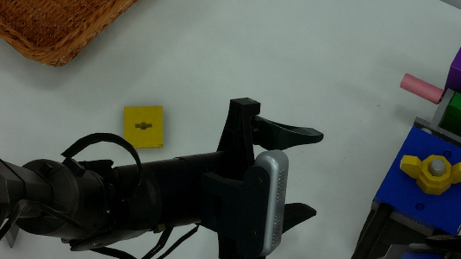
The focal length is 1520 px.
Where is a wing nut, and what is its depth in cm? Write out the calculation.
Position in the image: (410, 165)
Edge pixels: (432, 194), (438, 155)
Size in pixels = sqrt((438 - 432)^2 + (194 - 155)^2) = 39 px
True size ≈ 3.9 cm
Depth = focal length * true size / size in pixels = 1520 * 3.9 / 39 = 152.0 cm
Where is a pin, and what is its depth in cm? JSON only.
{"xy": [408, 85], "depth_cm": 158.1}
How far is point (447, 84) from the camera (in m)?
1.589
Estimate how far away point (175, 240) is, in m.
1.605
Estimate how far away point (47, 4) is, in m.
1.722
